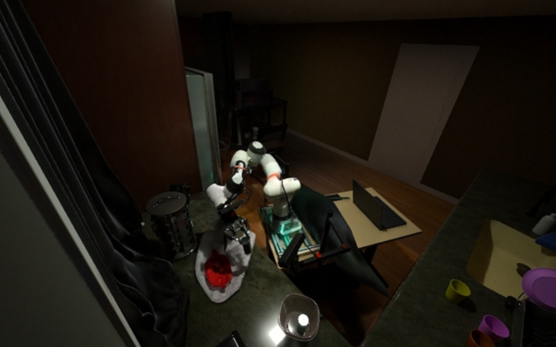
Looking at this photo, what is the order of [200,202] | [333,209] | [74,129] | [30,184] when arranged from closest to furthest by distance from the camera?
[30,184], [74,129], [333,209], [200,202]

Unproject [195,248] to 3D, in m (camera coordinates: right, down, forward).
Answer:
(-0.475, 0.436, 1.281)

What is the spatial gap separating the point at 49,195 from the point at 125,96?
1.064 metres

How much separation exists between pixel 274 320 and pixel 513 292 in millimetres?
1579

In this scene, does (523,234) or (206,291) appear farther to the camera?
(523,234)

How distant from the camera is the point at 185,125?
4.744 ft

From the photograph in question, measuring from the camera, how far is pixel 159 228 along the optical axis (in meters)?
1.062

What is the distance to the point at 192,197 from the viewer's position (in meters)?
1.687

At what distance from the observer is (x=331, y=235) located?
1399 mm

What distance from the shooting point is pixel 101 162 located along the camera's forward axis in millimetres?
1064

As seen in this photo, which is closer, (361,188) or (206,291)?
(206,291)

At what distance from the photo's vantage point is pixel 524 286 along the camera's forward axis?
98.4 centimetres

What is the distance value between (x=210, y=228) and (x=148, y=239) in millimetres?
355

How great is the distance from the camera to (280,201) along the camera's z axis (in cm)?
143.4

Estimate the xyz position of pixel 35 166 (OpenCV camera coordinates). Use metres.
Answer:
(-0.349, -0.010, 0.320)

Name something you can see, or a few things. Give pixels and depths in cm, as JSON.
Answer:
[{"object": "grey towel", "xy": [213, 239], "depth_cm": 132.2}, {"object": "yellow cup", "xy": [460, 292], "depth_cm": 107.3}, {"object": "dish rack", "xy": [517, 341], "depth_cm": 85.0}, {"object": "laptop", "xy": [383, 213], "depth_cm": 178.1}, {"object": "clear container", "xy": [297, 301], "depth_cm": 99.0}]

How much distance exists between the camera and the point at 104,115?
1.154m

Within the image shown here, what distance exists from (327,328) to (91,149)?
132.9 centimetres
